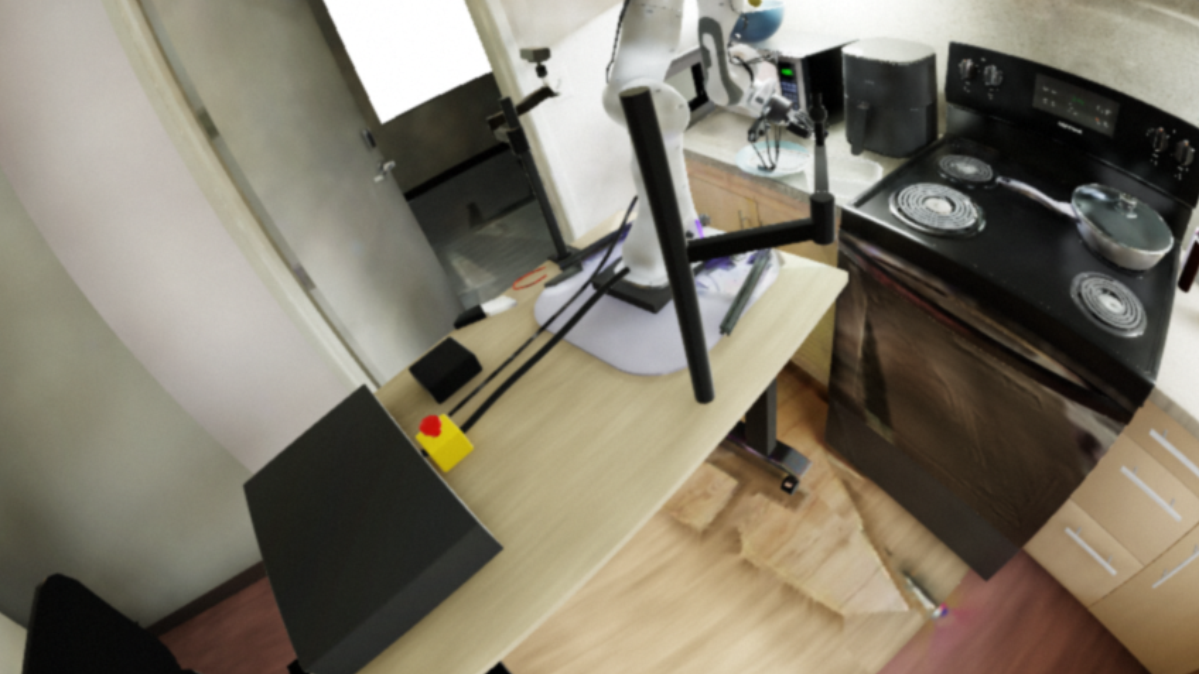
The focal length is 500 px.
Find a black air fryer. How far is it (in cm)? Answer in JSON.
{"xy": [901, 67], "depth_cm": 96.2}
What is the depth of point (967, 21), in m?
0.877
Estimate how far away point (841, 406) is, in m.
1.363
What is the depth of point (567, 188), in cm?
161.2
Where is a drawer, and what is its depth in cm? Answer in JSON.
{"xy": [1109, 495], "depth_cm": 62.8}
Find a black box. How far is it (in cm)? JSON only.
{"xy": [455, 359], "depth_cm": 99.0}
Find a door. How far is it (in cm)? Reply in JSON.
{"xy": [259, 67], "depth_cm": 131.7}
